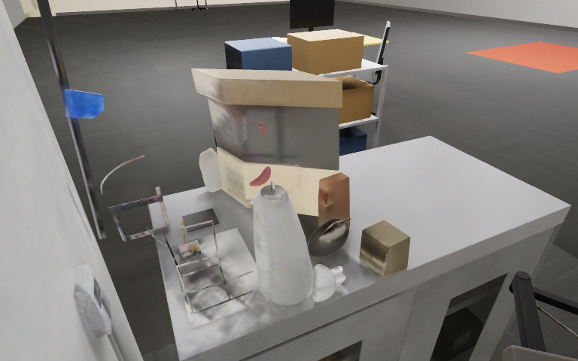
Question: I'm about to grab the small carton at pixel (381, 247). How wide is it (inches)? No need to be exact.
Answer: 3

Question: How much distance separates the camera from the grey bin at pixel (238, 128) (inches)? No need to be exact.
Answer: 28

